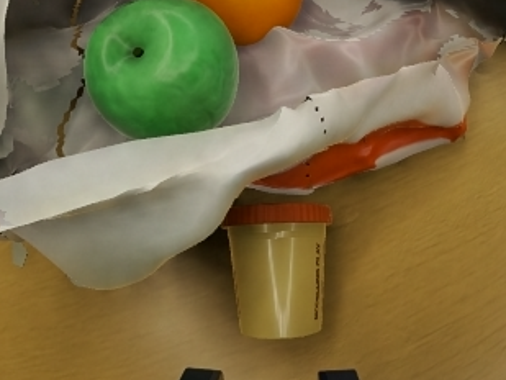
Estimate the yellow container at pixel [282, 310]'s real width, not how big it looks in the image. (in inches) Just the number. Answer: 1.5
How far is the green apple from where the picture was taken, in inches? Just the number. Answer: 6.0
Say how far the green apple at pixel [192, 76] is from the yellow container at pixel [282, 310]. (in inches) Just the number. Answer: 4.1
